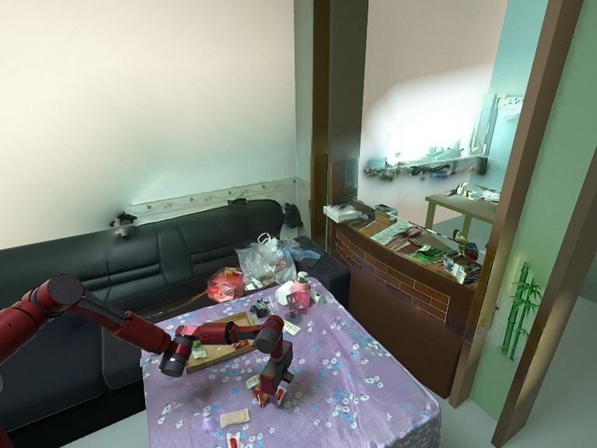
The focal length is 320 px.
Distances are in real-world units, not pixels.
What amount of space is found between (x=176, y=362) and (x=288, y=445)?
0.428 meters

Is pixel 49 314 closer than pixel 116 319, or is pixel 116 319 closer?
pixel 49 314

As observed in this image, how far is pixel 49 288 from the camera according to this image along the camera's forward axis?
29.74 inches

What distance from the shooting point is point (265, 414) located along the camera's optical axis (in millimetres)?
1062

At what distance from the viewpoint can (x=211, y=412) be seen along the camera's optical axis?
1.071 metres

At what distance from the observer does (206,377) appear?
119.4cm

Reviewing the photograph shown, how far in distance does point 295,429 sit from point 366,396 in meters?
0.268

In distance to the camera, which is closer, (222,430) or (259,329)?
(259,329)

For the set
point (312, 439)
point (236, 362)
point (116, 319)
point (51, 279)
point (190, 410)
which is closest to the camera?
point (51, 279)

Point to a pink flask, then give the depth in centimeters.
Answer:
[305, 291], 150.0 centimeters

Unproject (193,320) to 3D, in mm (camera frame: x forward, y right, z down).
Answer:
(1477, -492, 448)

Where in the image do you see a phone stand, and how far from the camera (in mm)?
(295, 315), 1500 mm

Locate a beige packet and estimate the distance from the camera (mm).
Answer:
(228, 417), 1040 mm

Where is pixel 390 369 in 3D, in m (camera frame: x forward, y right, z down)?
(1.215, 0.354, 0.557)

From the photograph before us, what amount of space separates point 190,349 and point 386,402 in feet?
2.251

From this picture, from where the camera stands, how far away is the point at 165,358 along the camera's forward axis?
3.148 feet

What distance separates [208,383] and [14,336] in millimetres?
658

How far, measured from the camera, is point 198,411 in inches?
42.28

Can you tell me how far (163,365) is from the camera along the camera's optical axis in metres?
0.948

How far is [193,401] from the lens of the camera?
1.104m
